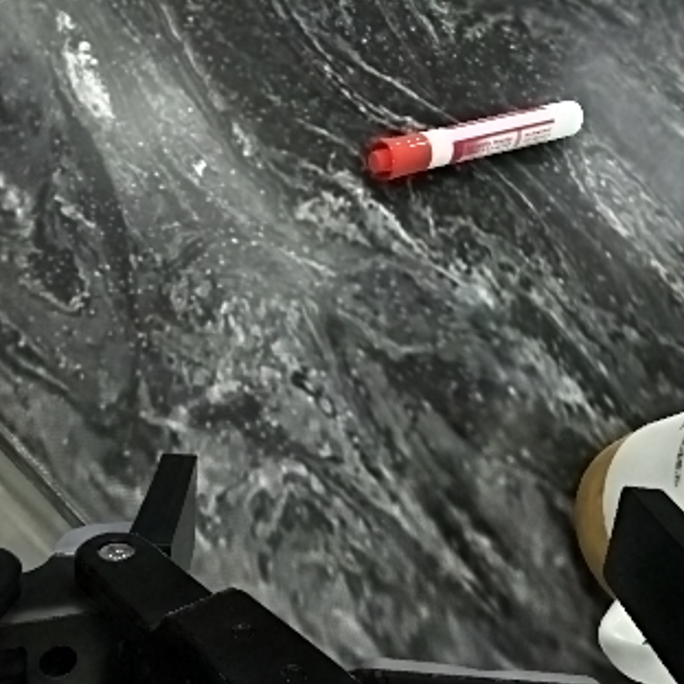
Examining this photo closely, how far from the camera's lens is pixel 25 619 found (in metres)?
0.101

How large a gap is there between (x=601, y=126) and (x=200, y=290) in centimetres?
24.5

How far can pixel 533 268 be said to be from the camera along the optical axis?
1.304 ft

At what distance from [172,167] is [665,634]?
0.277m

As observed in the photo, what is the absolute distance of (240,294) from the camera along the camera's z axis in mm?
338

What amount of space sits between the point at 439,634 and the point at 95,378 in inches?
6.80

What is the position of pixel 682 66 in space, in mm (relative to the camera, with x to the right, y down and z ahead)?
(191, -154, 484)

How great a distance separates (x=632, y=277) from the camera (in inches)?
16.43

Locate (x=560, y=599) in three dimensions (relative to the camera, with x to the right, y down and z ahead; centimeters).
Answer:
(9.2, 11.1, 34.2)

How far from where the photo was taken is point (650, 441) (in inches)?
12.60

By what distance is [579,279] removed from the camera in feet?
1.329

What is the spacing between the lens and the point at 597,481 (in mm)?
338

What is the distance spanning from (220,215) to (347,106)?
0.301ft

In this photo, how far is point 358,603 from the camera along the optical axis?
0.310 meters

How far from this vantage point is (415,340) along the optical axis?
1.182 feet

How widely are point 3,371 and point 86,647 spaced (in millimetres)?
211

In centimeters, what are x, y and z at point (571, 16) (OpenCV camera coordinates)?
(12.4, -17.8, 46.6)

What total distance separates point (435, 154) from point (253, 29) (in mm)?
107
